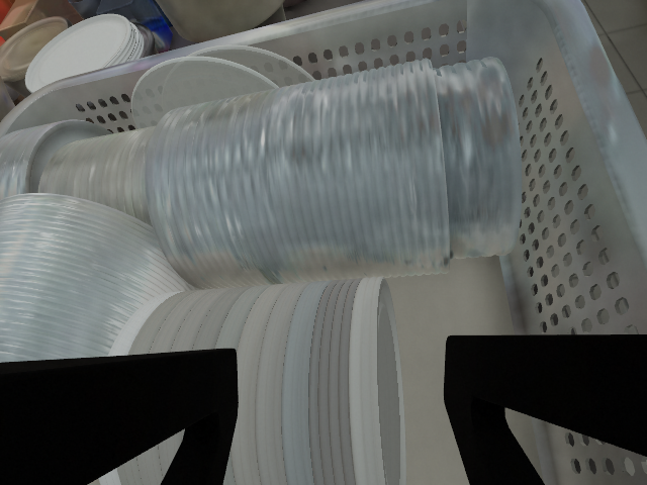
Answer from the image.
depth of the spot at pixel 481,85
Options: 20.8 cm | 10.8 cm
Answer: 20.8 cm
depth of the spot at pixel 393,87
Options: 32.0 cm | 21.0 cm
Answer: 21.0 cm
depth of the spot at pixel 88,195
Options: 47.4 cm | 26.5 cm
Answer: 26.5 cm
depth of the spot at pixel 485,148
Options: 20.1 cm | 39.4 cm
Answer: 20.1 cm
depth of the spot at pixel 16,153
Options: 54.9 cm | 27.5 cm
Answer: 27.5 cm
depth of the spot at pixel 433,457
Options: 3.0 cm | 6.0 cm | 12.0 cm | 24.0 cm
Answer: 24.0 cm
